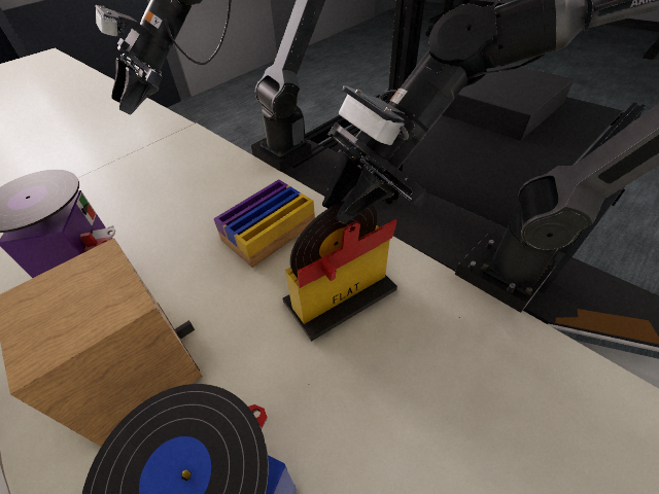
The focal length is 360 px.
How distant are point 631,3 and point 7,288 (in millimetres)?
996

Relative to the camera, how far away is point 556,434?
0.478 m

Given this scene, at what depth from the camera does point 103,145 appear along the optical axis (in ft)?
3.364

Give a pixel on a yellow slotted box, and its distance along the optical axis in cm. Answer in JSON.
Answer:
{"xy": [325, 278], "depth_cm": 53.6}

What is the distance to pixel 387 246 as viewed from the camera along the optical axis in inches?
22.94

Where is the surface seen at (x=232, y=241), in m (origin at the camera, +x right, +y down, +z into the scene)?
(-0.188, -0.011, 0.681)

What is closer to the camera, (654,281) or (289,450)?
(289,450)

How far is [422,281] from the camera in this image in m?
0.649

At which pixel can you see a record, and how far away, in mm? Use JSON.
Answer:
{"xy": [36, 200], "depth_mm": 525}

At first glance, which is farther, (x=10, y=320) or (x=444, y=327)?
(x=444, y=327)

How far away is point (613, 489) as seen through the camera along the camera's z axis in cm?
43.8

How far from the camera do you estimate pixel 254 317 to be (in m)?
0.606

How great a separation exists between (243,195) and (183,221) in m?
0.149

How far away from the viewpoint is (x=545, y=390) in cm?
51.6

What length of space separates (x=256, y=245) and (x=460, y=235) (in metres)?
0.396

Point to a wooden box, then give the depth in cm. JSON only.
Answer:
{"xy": [59, 321], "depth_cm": 39.0}

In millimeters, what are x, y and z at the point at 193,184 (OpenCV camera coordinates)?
(-339, -155, 872)

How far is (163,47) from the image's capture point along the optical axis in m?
0.599

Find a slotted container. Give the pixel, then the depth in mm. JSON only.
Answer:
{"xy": [258, 223], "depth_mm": 674}

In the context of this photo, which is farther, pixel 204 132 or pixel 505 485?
pixel 204 132

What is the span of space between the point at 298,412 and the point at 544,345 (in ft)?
1.236
